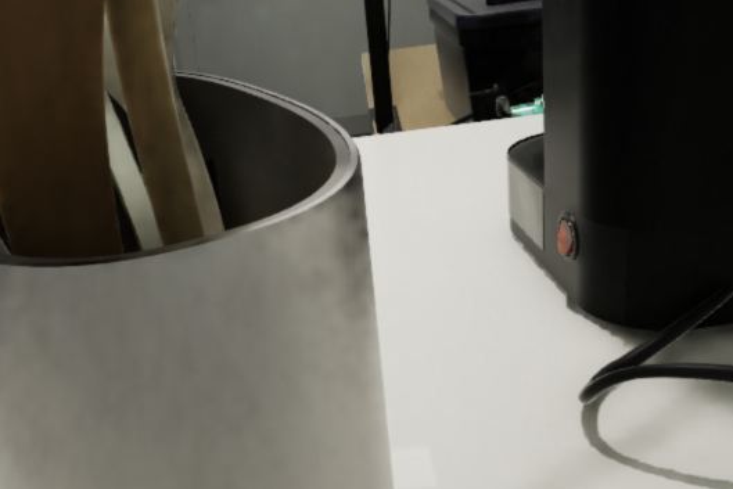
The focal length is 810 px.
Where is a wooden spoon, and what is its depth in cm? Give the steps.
Pixel: (157, 140)
Opposite edges: (123, 99), (173, 89)
Span in pixels = √((173 − 123)² + (99 − 89)²) = 51 px
True span ≈ 1.1 cm
Distance from the camera = focal length × true span / span in pixels = 810 × 1.1 / 51 = 17.5 cm
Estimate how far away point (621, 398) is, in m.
0.299
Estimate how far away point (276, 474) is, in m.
0.153
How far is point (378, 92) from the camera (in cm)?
136.5
